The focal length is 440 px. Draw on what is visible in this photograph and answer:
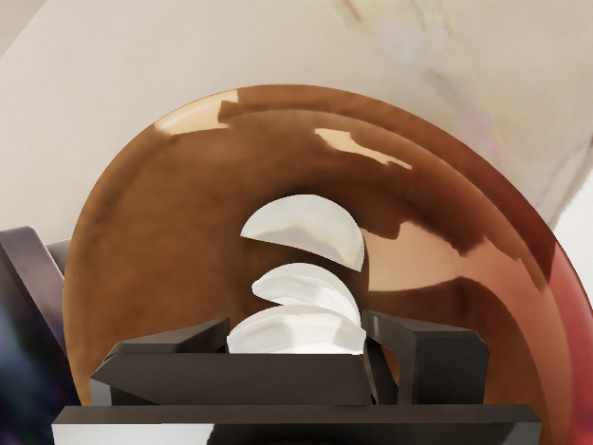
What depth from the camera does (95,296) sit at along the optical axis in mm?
199

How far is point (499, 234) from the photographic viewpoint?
0.562 feet

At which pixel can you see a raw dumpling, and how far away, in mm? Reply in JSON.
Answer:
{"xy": [314, 223], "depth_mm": 225}

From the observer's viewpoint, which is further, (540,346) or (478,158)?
(540,346)

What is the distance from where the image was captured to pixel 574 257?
0.201 meters

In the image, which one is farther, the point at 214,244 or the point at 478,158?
the point at 214,244

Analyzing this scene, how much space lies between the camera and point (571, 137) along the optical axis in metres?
0.193

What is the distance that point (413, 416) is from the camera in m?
0.095

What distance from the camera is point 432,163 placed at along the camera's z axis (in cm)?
17.2

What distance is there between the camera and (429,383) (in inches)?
4.89

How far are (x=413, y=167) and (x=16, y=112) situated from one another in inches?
10.82

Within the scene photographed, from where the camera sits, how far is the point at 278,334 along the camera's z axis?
18.5 cm

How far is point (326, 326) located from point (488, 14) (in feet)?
0.502

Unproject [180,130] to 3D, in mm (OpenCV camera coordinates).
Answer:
(-41, -33, 158)

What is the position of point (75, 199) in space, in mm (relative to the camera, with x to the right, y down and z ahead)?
(-151, -16, 303)

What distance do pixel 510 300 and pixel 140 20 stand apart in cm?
24.6

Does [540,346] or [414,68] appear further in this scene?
[414,68]

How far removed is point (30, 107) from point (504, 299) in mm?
313
